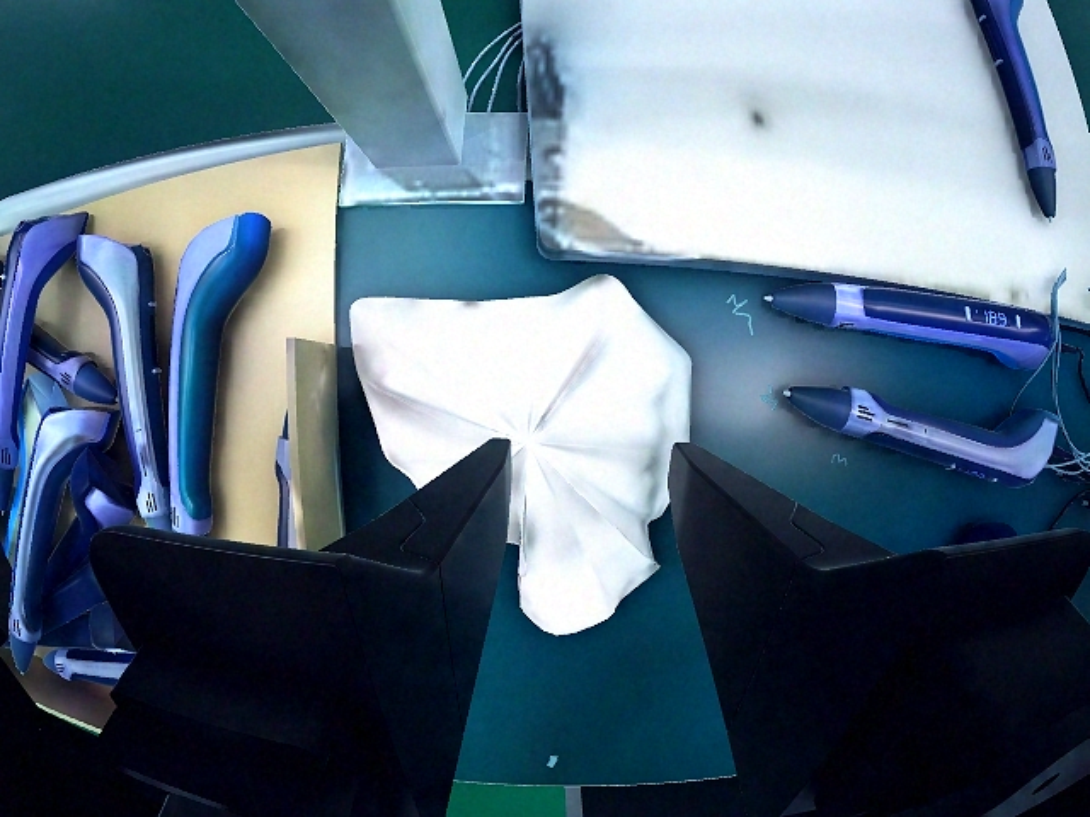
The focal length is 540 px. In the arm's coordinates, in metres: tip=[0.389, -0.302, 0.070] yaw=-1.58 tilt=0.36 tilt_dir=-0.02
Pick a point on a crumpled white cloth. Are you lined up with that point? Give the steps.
Crumpled white cloth: pixel (602, 375)
Where the gripper would land: (570, 424)
Error right in the picture ≈ 0.012 m
Error up in the picture ≈ 0.019 m
Picture right, in the arm's axes = (cos(yaw), sin(yaw)) = (cos(-1.58), sin(-1.58)) = (-0.009, -1.000)
Picture up, in the arm's axes = (-sin(yaw), cos(yaw)) = (1.000, -0.009)
Move = error right * picture right + error up * picture up = 0.012 * (-0.009, -1.000) + 0.019 * (1.000, -0.009) = (0.019, -0.012) m
New position = tip + move = (0.389, -0.302) + (0.019, -0.012) = (0.408, -0.314) m
Length of the move = sqrt(0.019^2 + (-0.012)^2) = 0.022 m
Lined up (within 0.02 m)? 0.022 >= 0.02, so no
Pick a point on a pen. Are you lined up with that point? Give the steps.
Pen: pixel (57, 368)
Where the gripper would land: (570, 424)
Error right in the picture ≈ -0.284 m
Error up in the picture ≈ 0.019 m
Picture right, in the arm's axes = (cos(yaw), sin(yaw)) = (cos(-1.58), sin(-1.58)) = (-0.009, -1.000)
Picture up, in the arm's axes = (-sin(yaw), cos(yaw)) = (1.000, -0.009)
Move = error right * picture right + error up * picture up = -0.284 * (-0.009, -1.000) + 0.019 * (1.000, -0.009) = (0.022, 0.284) m
New position = tip + move = (0.389, -0.302) + (0.022, 0.284) = (0.411, -0.018) m
Length of the move = sqrt(0.022^2 + 0.284^2) = 0.285 m
Lined up (within 0.02 m)? 0.285 >= 0.02, so no
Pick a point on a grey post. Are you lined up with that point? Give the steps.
Grey post: pixel (406, 123)
Where the gripper would land: (570, 424)
Error right in the picture ≈ -0.066 m
Error up in the picture ≈ 0.114 m
Picture right, in the arm's axes = (cos(yaw), sin(yaw)) = (cos(-1.58), sin(-1.58)) = (-0.009, -1.000)
Picture up, in the arm's axes = (-sin(yaw), cos(yaw)) = (1.000, -0.009)
Move = error right * picture right + error up * picture up = -0.066 * (-0.009, -1.000) + 0.114 * (1.000, -0.009) = (0.115, 0.065) m
New position = tip + move = (0.389, -0.302) + (0.115, 0.065) = (0.504, -0.237) m
Length of the move = sqrt(0.115^2 + 0.065^2) = 0.132 m
Lined up (within 0.02 m)? 0.132 >= 0.02, so no
